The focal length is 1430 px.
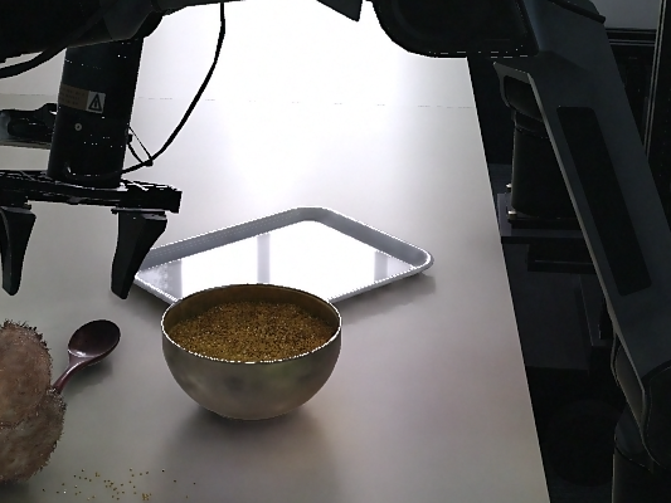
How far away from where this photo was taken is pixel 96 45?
42.05 inches

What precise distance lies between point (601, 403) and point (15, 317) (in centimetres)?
135.4

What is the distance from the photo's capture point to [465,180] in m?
1.60

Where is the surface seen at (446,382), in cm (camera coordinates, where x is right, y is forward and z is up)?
(9.0, 116.8, -10.7)

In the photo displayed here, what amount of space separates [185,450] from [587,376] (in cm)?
142.0

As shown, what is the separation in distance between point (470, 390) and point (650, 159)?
0.772ft

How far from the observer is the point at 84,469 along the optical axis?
1.04m

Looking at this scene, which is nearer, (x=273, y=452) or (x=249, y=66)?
(x=273, y=452)

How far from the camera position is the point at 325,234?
144.1cm

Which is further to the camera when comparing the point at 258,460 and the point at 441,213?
the point at 441,213

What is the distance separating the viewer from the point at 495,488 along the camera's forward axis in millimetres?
1024

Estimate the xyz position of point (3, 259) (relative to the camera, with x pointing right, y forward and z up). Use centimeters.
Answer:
(-25.7, 111.0, -0.6)

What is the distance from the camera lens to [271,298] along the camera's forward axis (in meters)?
1.17

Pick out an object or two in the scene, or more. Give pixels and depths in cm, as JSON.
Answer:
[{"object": "dark red spoon", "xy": [100, 333], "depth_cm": 121.2}]

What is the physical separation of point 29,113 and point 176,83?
783mm

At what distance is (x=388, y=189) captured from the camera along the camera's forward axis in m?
1.57

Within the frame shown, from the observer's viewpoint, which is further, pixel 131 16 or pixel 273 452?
pixel 273 452

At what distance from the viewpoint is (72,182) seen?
42.83 inches
